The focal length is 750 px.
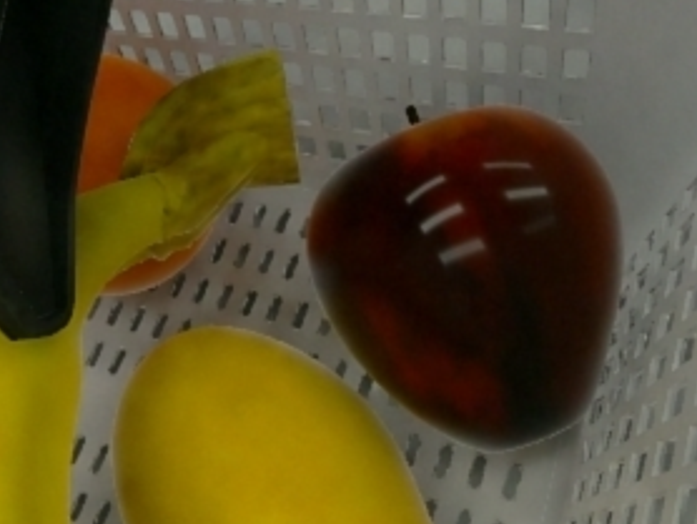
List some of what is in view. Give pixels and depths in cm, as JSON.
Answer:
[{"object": "yellow mango", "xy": [209, 495], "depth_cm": 15.4}, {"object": "dark red apple", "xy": [490, 339], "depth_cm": 16.0}]

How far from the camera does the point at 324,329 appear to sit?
24.7 centimetres

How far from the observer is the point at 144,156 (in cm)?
16.7

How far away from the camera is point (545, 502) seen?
201mm

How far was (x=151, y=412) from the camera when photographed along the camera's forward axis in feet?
0.561

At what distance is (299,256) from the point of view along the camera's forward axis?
0.255 metres

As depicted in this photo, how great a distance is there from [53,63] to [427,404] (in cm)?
10.6

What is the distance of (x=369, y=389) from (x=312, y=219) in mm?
70

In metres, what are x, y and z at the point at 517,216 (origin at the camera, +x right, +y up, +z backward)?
(0.035, 0.009, -0.159)

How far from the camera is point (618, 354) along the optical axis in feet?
0.626

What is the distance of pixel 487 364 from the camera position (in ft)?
0.530

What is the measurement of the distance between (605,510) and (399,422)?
7.2 centimetres

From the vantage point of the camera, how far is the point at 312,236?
18.7 cm

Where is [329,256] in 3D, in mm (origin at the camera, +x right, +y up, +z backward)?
(-5, 1, -179)

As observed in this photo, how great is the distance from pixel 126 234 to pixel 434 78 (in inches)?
4.04

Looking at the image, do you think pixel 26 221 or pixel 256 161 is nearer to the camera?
pixel 26 221

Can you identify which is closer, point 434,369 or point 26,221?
point 26,221
